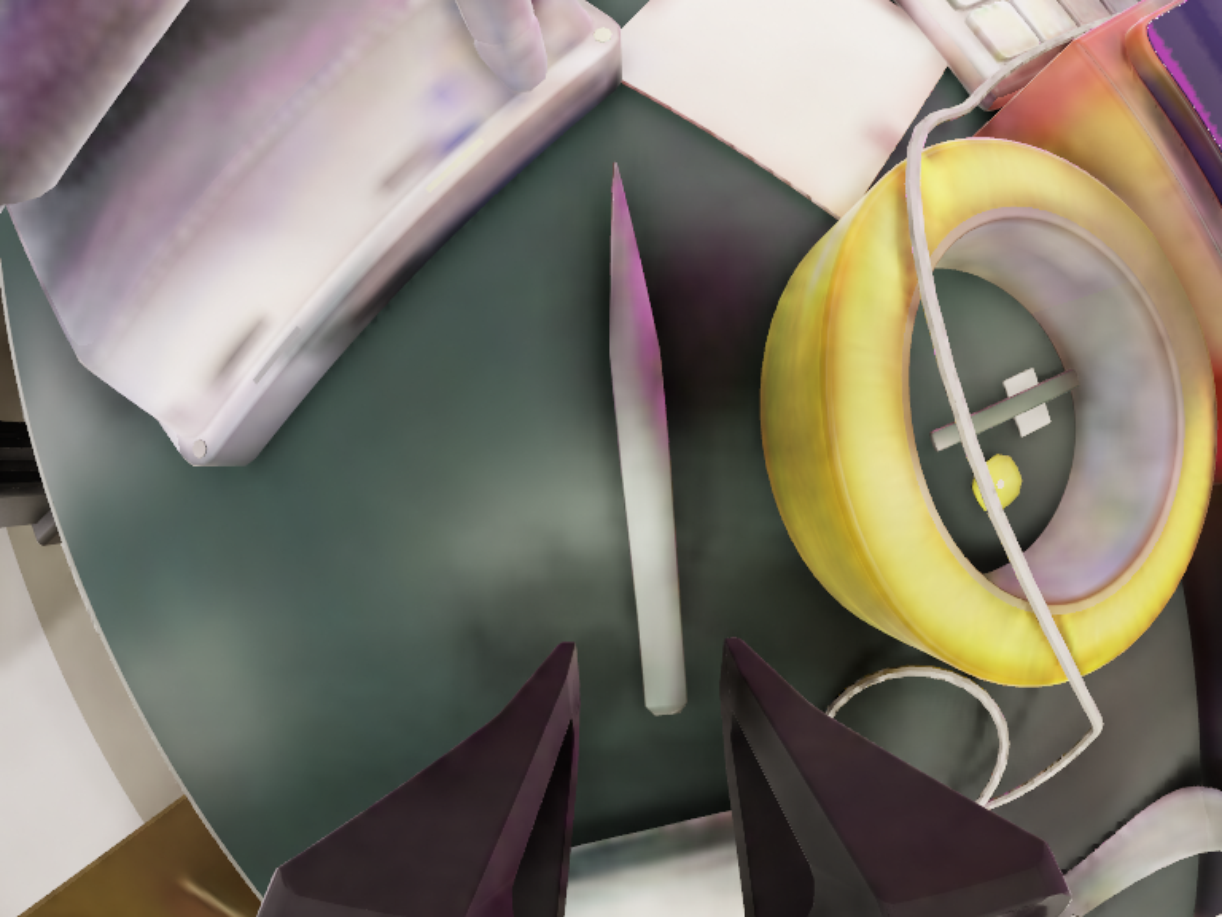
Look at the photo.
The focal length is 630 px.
For the slim pointed utensil, the width is 11 mm.
Seen from the camera, of the slim pointed utensil and the thin cable the further one is the slim pointed utensil.
